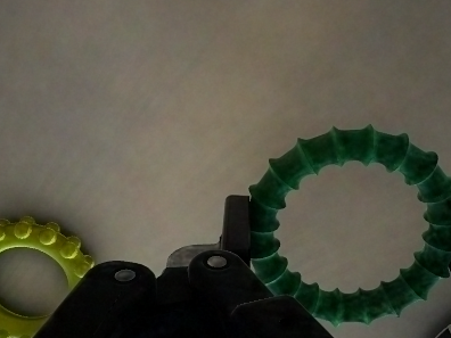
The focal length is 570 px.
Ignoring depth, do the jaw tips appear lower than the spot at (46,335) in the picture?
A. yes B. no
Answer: B
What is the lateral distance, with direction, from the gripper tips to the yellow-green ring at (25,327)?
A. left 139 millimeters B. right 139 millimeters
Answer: A
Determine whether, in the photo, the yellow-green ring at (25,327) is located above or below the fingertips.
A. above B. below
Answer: B
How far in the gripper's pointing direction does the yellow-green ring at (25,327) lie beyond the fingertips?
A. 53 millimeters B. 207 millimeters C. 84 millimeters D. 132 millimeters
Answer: C
